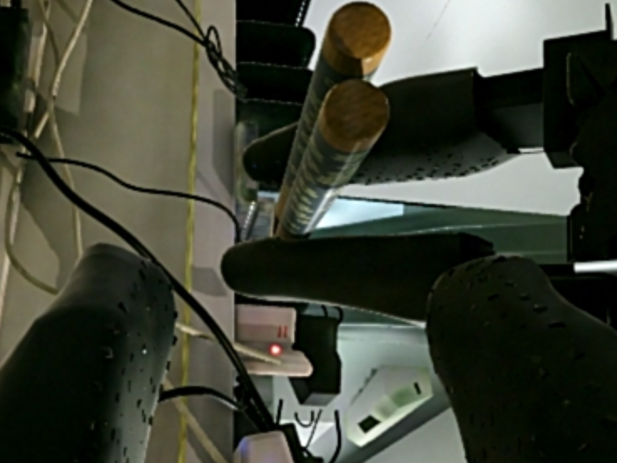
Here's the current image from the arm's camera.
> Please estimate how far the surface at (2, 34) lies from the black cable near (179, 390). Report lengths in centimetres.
It's about 40.5 cm.
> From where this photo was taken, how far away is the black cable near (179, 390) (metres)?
Somewhere near 0.548 m.
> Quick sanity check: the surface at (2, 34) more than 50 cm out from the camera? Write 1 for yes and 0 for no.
1
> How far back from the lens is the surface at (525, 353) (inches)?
Estimated at 2.9 in.
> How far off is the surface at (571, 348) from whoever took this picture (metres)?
Roughly 0.071 m from the viewpoint.
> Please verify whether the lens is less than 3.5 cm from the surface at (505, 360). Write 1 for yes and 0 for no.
0
